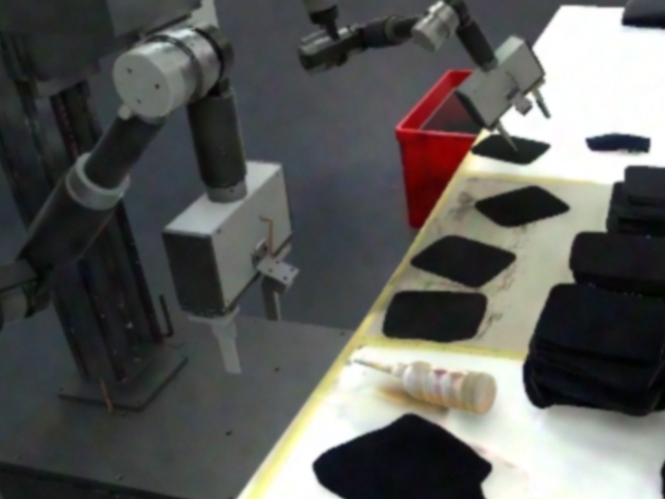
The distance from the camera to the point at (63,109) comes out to 4.5 ft.
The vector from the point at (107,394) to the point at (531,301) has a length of 3.0 ft.
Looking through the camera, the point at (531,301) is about 3.4 ft away.
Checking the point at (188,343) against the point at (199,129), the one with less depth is the point at (199,129).
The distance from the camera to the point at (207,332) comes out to 5.8 ft.
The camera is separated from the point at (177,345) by 5.7 ft.
